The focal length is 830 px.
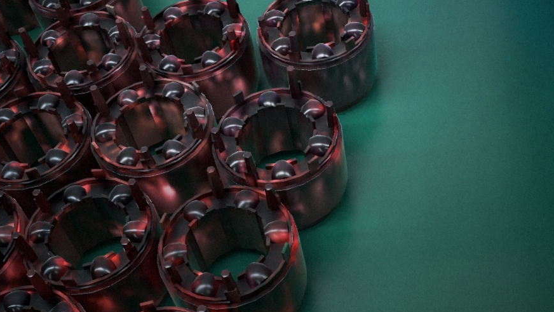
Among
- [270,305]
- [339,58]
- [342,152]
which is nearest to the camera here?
[270,305]

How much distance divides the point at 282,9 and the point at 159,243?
123 millimetres

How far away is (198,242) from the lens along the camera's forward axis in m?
0.294

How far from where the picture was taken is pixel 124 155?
30.8cm

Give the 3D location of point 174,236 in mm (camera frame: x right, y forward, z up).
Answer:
(-36, 287, -28)

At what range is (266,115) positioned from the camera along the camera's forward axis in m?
0.319

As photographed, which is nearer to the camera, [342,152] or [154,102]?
[342,152]

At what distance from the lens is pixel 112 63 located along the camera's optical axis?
34.2 cm

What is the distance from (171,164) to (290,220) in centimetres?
5.4

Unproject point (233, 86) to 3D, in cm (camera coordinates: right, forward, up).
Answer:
(-1.8, 34.5, 2.9)

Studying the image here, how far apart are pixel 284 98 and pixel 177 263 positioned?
0.263 feet

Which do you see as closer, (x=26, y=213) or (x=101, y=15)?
(x=26, y=213)

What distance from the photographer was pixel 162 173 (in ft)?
1.006

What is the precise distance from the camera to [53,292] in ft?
0.910

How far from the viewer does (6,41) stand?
36.2 cm

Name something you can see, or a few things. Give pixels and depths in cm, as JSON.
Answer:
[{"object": "stator", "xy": [190, 236], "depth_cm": 28.9}]

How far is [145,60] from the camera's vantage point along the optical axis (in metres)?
0.340
